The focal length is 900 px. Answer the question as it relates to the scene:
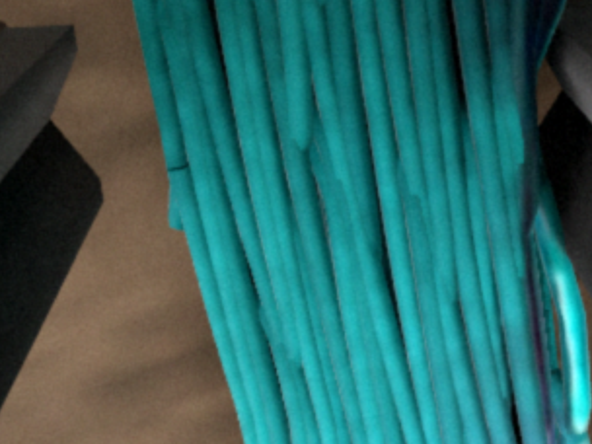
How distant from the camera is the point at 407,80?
86 mm

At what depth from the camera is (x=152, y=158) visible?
135 mm

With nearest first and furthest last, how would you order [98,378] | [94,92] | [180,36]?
[180,36] → [94,92] → [98,378]

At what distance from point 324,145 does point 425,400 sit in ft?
0.10

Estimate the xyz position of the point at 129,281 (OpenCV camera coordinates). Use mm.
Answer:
(-26, 9, 144)

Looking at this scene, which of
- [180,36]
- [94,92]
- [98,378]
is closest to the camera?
[180,36]

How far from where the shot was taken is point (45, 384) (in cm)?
15.3

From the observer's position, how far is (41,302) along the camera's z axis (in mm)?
86

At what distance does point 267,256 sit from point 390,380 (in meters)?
0.02

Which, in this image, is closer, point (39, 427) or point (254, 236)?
point (254, 236)

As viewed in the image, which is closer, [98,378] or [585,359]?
[585,359]

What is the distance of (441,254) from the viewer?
9.1cm

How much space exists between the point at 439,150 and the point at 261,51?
0.065 feet

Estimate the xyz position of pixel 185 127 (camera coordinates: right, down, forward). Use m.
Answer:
(-0.011, -0.010, 0.093)

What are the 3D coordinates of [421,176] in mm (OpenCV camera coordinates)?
(12, -5, 89)

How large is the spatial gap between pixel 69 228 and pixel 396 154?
1.38 inches

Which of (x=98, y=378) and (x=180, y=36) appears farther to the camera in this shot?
(x=98, y=378)

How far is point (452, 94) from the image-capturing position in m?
0.09

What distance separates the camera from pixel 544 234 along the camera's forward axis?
0.09 m

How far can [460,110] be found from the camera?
0.09 m

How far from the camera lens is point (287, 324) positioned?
10.0 cm

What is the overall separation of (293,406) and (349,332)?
1.3cm

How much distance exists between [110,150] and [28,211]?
4.5cm
